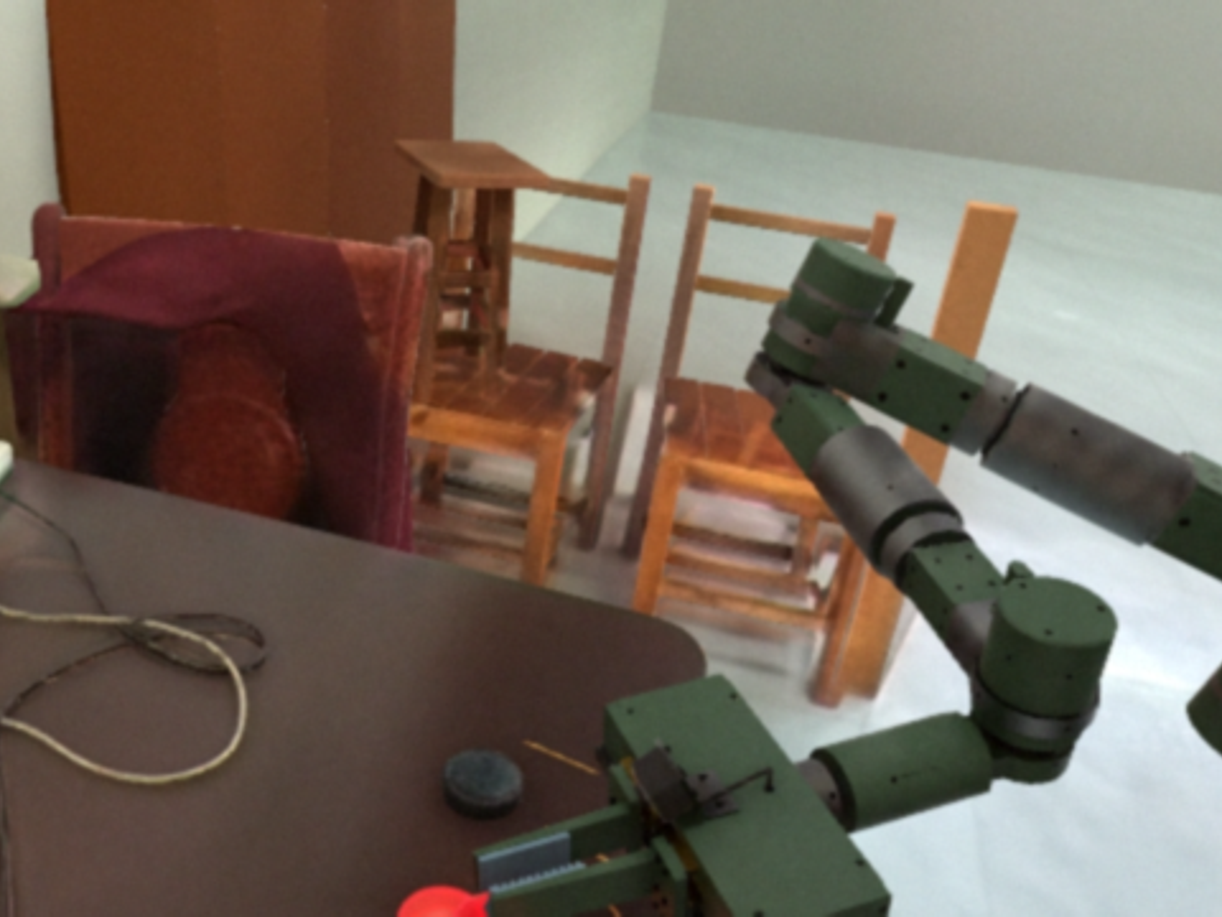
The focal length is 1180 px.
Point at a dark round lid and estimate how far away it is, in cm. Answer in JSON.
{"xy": [462, 775], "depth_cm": 74.2}
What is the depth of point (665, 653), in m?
0.906
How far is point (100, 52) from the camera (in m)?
1.596
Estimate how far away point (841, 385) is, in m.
0.829
